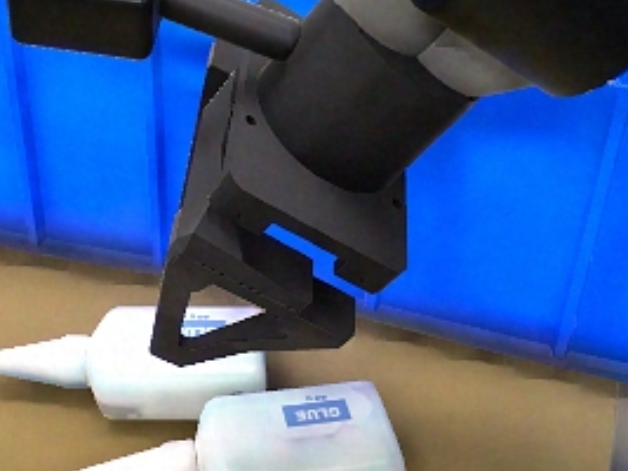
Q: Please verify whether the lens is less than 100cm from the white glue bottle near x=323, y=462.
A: Yes.
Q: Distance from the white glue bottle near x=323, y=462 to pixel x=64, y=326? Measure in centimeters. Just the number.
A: 17.8
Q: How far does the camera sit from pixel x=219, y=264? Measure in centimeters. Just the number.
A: 29.4
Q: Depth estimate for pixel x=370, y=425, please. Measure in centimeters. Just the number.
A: 40.4
